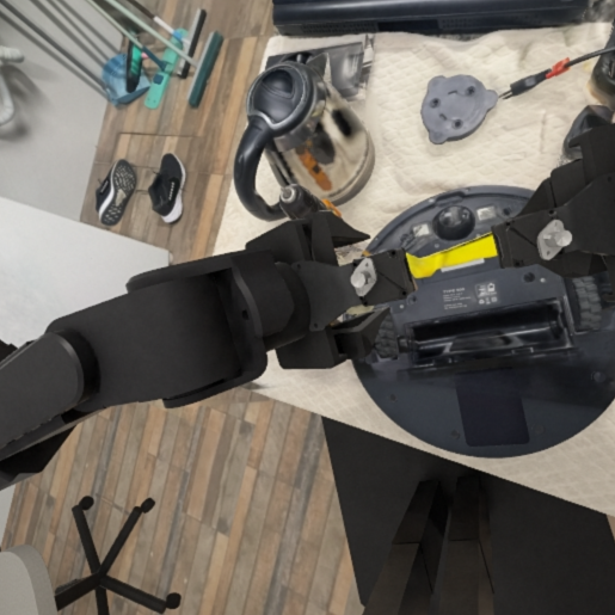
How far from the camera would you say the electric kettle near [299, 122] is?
18.3 in
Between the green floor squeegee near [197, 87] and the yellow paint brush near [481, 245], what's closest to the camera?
The yellow paint brush
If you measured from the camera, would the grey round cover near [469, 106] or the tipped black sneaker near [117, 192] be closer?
The grey round cover
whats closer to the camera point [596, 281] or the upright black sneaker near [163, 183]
Point [596, 281]
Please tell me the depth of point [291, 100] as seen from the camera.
18.0 in
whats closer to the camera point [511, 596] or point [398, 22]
Point [398, 22]
